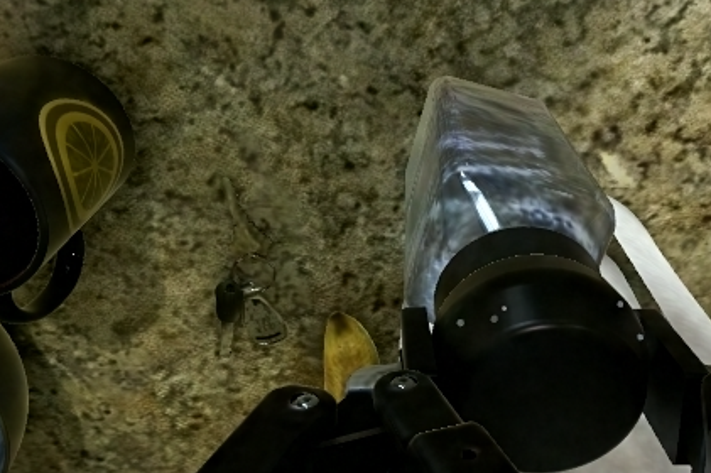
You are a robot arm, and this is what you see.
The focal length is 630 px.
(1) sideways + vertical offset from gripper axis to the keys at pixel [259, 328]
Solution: Left: 4.8 inches, down: 3.8 inches
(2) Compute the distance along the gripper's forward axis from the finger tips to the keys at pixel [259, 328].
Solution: 8.2 inches
